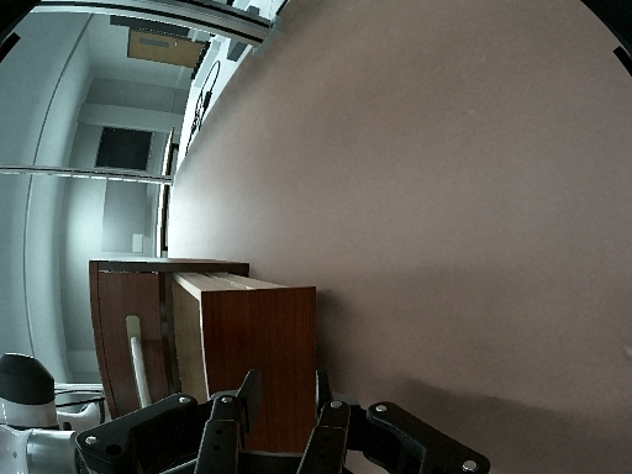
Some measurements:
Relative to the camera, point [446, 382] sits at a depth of 0.128 m.
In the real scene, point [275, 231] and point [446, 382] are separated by 0.226 m, point to point.
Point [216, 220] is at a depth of 0.508 m.
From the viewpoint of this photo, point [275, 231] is 0.299 m away.
